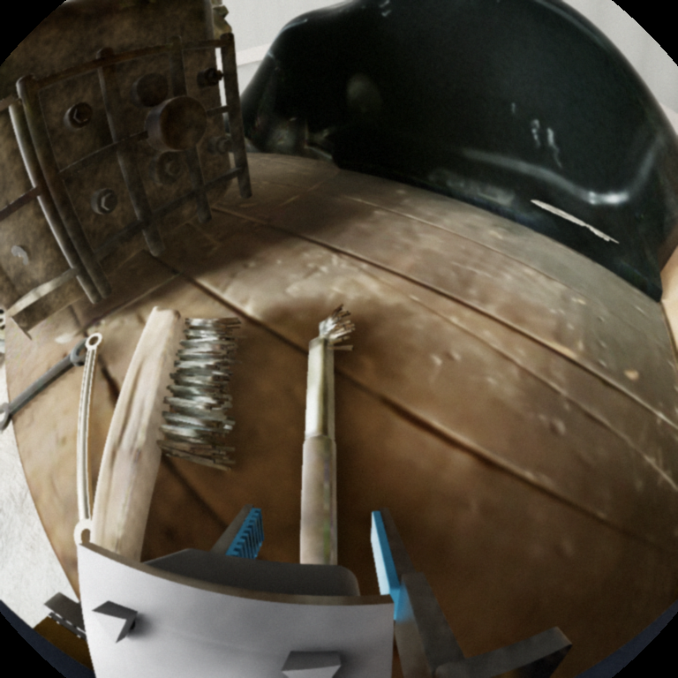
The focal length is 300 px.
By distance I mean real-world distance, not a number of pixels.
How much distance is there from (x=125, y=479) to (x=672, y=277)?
569 millimetres

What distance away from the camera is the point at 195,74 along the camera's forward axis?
0.188 m

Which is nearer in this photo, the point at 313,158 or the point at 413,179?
the point at 413,179

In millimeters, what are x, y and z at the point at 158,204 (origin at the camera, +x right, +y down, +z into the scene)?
(-177, -132, 237)

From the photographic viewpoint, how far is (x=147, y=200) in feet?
0.713

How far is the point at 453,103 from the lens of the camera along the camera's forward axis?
263mm

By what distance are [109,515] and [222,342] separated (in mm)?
123

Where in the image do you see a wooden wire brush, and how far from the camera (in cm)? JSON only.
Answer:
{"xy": [133, 480], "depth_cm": 11.0}

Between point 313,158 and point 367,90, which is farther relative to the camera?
point 313,158

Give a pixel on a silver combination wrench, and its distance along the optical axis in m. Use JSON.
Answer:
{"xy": [82, 494], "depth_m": 0.110}

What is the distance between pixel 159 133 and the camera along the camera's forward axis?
6.87 inches

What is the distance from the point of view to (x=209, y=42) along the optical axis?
16.8 cm

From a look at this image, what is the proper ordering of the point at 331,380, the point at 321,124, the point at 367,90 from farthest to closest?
the point at 321,124 → the point at 367,90 → the point at 331,380

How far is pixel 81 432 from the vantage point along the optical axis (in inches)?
5.31

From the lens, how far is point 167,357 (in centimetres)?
16.3

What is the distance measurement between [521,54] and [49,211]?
44.4cm

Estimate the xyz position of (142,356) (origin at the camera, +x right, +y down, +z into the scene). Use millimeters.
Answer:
(-120, 11, 156)

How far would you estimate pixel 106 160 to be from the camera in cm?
16.8

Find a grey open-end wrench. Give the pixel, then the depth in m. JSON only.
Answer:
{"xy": [34, 387], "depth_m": 0.154}

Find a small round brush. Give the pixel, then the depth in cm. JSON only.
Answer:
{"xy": [312, 514], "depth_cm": 11.2}

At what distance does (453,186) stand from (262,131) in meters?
0.398
